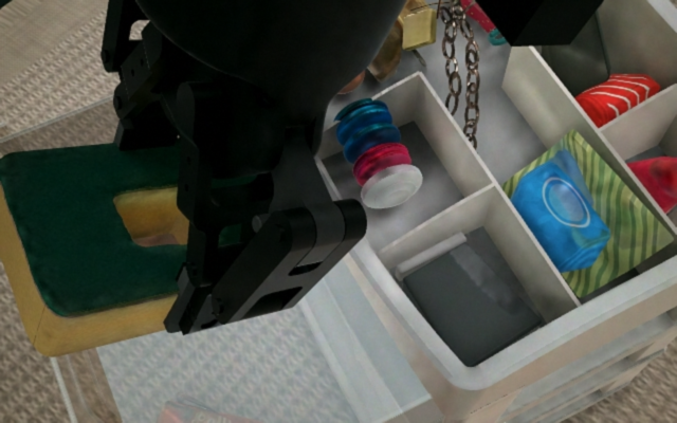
[request] Which is the closer of the two, the surface at [624, 1] or the surface at [322, 79]? Reply in plain English.
[reply] The surface at [322, 79] is closest.
[request] What distance is the dark metal links near [456, 94] from the camera at, in millimeters? Reply in plain English.
[reply] Approximately 320 mm.
[request] Give me the depth of the surface at [69, 8]. (in millimeters) Reply in plain English.
[reply] Its depth is about 639 mm.
[request] Find the distance between the surface at [322, 79] and the dark metal links near [456, 94]. (in millimeters) Reply in plain English.
[reply] Looks like 129 mm.
[request] So how far away from us is the yellow tag near [426, 25] in this picture, in millimeters? Reply in plain English.
[reply] 344 mm from the camera.
